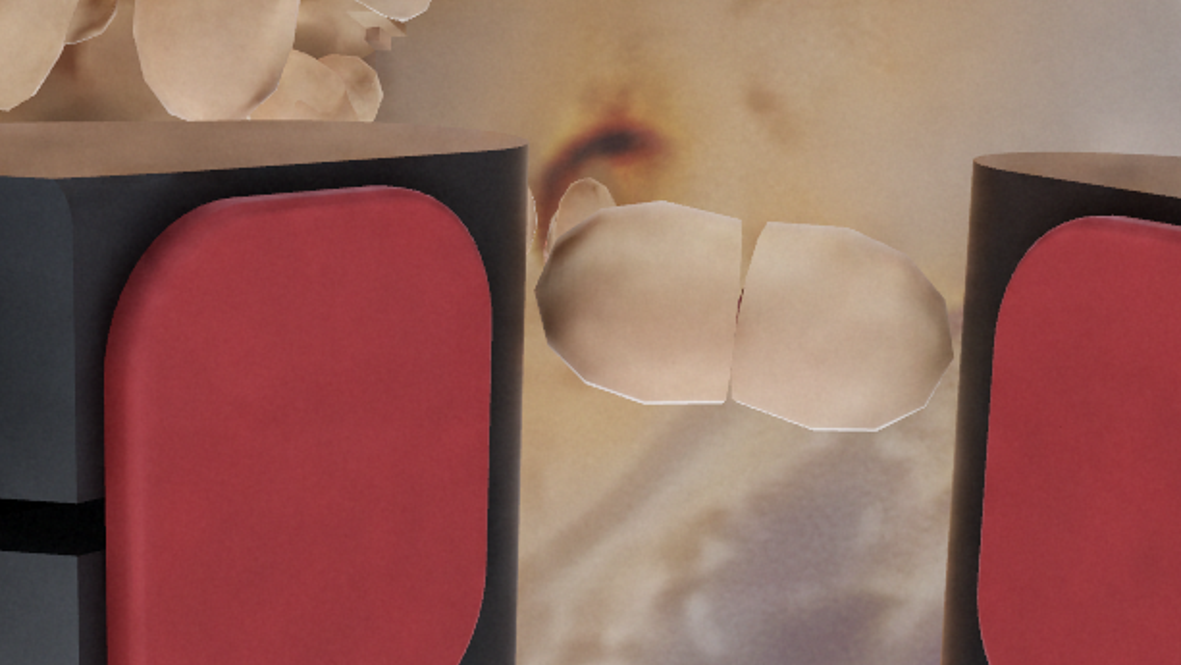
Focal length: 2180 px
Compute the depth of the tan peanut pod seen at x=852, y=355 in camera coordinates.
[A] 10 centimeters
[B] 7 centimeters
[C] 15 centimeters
C

